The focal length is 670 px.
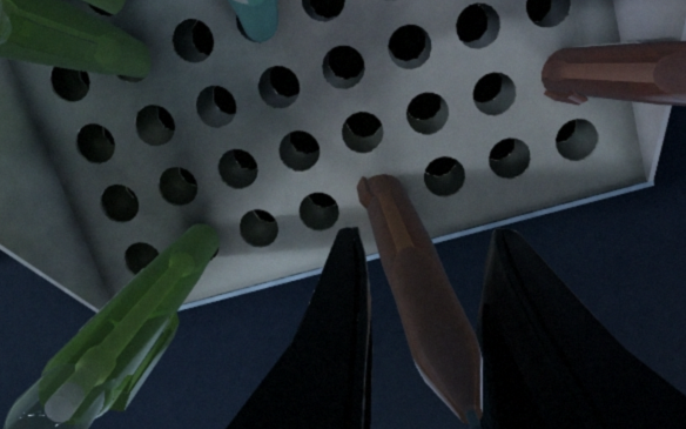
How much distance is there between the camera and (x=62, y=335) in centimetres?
24.1

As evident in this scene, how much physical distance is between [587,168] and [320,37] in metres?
0.078

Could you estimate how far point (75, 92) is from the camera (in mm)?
199

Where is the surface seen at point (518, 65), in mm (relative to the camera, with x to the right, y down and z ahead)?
(45, -38, 172)

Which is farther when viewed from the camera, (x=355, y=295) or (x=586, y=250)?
(x=586, y=250)

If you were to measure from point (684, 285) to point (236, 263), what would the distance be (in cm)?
14.7

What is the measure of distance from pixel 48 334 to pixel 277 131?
126mm

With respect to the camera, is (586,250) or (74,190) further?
(586,250)

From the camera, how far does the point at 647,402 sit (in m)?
0.070

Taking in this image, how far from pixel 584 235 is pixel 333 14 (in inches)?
4.21

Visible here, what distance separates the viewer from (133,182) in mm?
187

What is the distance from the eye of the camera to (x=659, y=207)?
21.6 cm

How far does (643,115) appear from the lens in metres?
0.167

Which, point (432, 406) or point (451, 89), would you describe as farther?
point (432, 406)

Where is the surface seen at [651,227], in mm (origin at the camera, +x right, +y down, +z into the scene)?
(100, 4, 218)

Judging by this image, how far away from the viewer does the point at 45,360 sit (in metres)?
0.245

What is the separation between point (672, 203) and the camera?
215 mm
